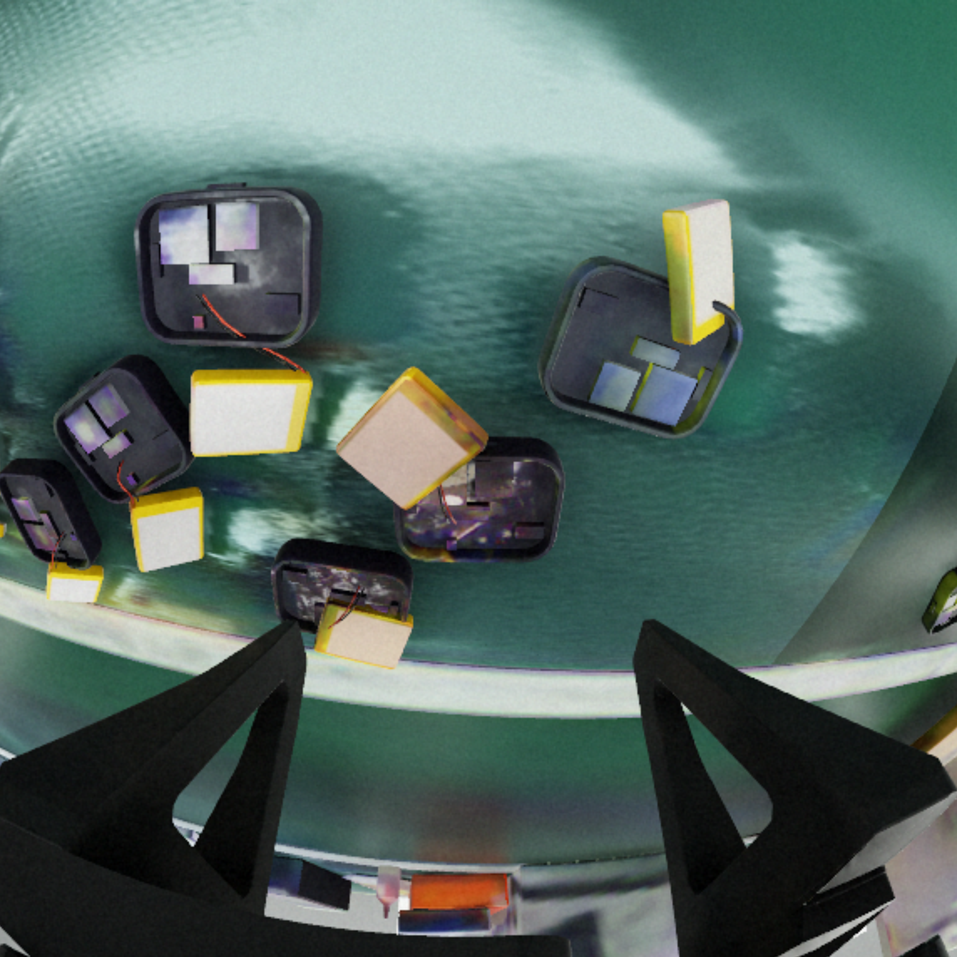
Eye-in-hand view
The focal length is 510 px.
Input: If I want the fingers aimed exactly at the point at <318, 248>, how do I shift them without going forward, in centimetres?
Output: Left 3.8 cm and up 8.6 cm.
Input: If I want the fingers aimed exactly at the point at <268, 225>, how do I shift them without going forward, in centimetres?
Output: Left 5.0 cm and up 9.3 cm.
Input: If I want the fingers aimed exactly at the point at <56, 680>, how do I shift them without going forward, in centimetres?
Output: Left 29.8 cm and down 16.7 cm.
